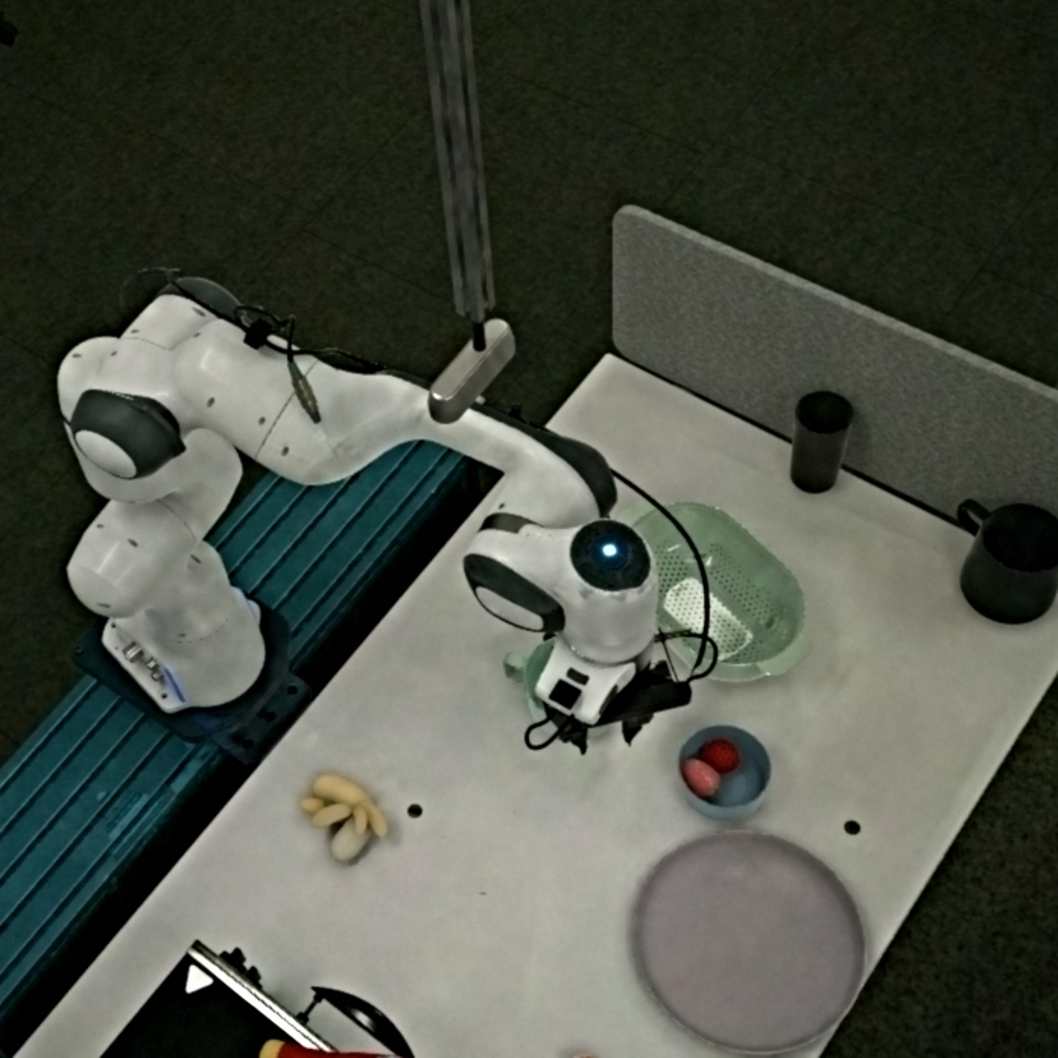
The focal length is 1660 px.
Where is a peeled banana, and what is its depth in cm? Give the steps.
Position in the image: (342, 803)
Endpoints: (318, 776), (363, 844)
Apparent span = sqrt((363 - 318)^2 + (844 - 776)^2) = 82 px
Actual span ≈ 10.7 cm
Distance = focal length * actual span / apparent span = 1660 * 10.7 / 82 = 216.6 cm
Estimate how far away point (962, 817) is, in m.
2.03
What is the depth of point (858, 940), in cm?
195.7
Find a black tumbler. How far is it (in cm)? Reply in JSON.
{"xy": [810, 461], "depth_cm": 225.4}
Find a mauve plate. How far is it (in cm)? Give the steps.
Position in the image: (744, 959)
Endpoints: (664, 857), (834, 1027)
Apparent span = sqrt((834 - 664)^2 + (1027 - 857)^2) = 240 px
Actual span ≈ 26.9 cm
Distance = focal length * actual span / apparent span = 1660 * 26.9 / 240 = 186.1 cm
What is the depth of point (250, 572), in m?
2.37
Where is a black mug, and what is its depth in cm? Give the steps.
Position in the image: (1016, 573)
Endpoints: (1005, 624), (1015, 503)
Apparent span = sqrt((1015 - 1005)^2 + (624 - 503)^2) = 121 px
Actual span ≈ 16.0 cm
Distance = focal length * actual span / apparent span = 1660 * 16.0 / 121 = 219.5 cm
